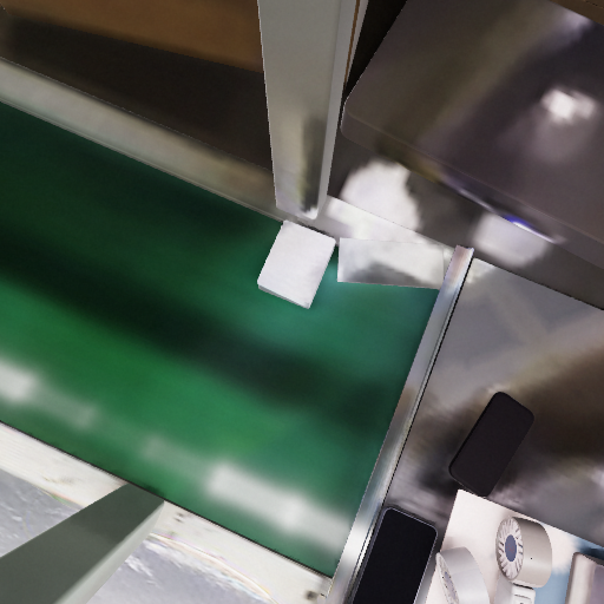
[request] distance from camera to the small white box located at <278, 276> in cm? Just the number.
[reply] 58.6
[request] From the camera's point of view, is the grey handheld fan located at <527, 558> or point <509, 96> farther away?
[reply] point <509, 96>
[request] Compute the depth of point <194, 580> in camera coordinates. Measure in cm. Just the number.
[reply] 53.6
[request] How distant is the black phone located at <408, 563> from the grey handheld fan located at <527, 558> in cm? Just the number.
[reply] 12.9
